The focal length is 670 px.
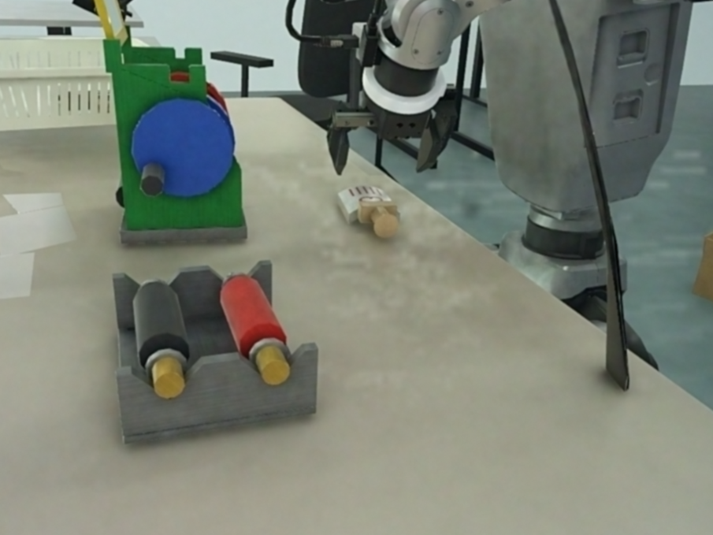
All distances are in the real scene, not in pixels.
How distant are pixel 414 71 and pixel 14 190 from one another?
43.5cm

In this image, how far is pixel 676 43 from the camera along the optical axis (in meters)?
0.609

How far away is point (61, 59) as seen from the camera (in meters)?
0.954

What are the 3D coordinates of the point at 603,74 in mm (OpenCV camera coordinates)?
(221, -172, 603)

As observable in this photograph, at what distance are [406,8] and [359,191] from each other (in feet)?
0.803

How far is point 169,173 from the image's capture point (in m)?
0.533

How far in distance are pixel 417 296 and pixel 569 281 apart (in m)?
0.285

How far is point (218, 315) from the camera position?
441 mm

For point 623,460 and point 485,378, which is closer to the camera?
point 623,460

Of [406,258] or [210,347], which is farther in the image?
[406,258]

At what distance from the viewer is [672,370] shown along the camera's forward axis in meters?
1.923

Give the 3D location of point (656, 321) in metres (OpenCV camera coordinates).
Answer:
(0.974, 0.177, 2.191)

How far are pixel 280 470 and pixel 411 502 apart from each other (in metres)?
0.065

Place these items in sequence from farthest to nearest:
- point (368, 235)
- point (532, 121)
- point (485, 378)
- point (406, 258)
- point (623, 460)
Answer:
1. point (532, 121)
2. point (368, 235)
3. point (406, 258)
4. point (485, 378)
5. point (623, 460)

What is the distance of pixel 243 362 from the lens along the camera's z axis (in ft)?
1.096

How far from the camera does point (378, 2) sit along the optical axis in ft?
1.528

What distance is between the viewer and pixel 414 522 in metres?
0.299
